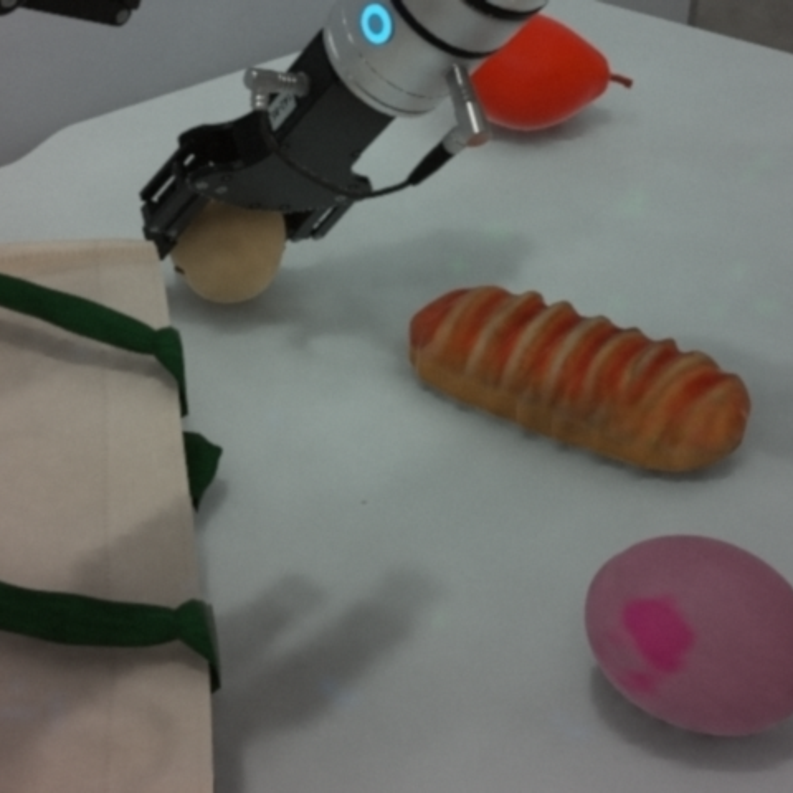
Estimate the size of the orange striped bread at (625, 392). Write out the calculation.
Real size ≈ 14.4 cm
Edges: (411, 318), (743, 434)
Size in the image = √((743 − 411)² + (434 − 318)²) = 352 px
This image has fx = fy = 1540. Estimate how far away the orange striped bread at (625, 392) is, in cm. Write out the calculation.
Distance from the camera = focal length × real size / size in the image = 1540 × 14.4 / 352 = 63.0 cm
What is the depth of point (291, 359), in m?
0.66
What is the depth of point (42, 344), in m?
0.56
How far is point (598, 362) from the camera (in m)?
0.60
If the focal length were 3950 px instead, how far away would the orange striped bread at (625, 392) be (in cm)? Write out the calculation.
Distance from the camera = focal length × real size / size in the image = 3950 × 14.4 / 352 = 161.6 cm
